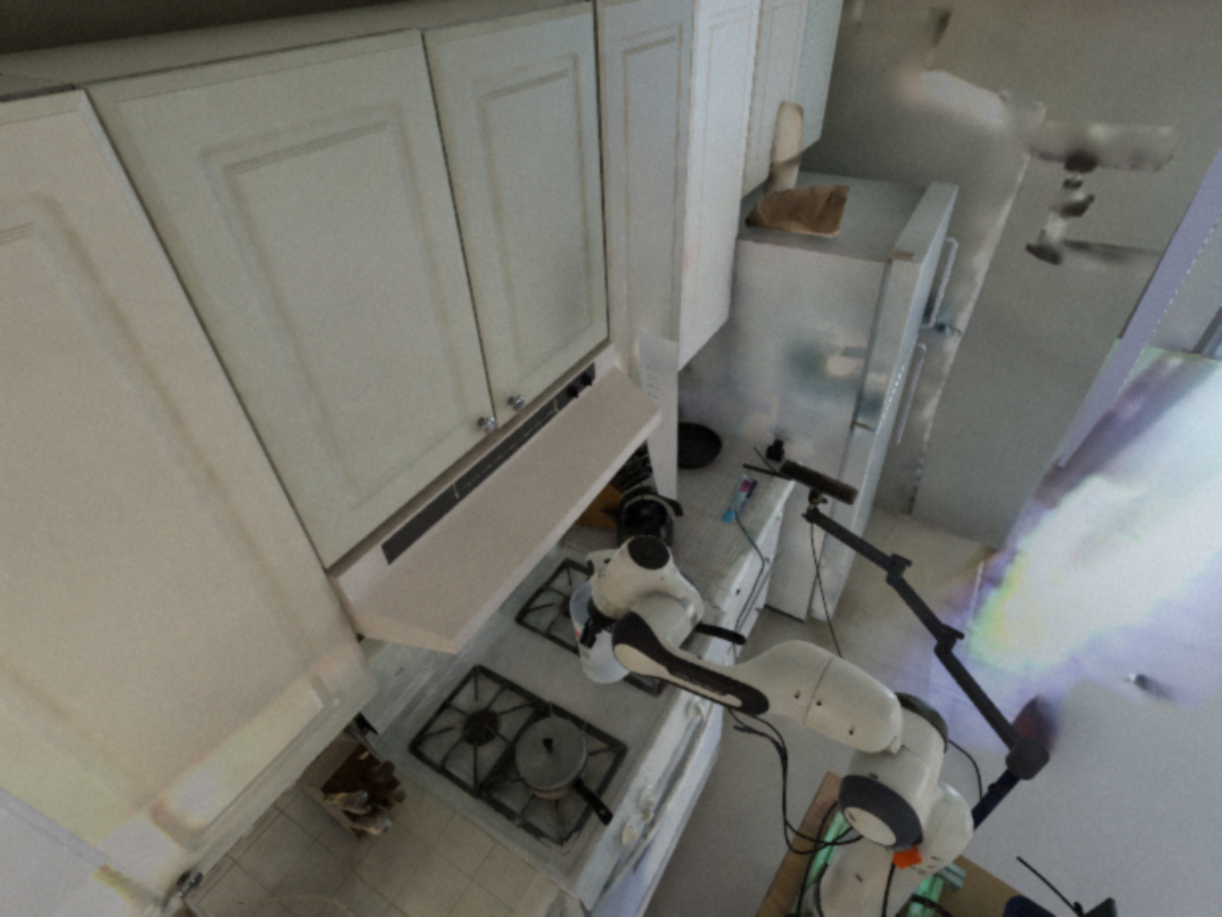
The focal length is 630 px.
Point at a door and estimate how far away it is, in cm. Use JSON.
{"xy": [532, 164], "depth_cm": 99.0}
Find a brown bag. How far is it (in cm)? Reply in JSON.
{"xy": [786, 214], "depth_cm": 181.4}
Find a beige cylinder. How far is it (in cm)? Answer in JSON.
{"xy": [786, 175], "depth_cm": 192.0}
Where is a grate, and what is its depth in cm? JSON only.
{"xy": [524, 694], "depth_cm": 157.1}
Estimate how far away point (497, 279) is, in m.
1.003
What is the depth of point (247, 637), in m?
0.806
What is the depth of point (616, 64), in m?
1.095
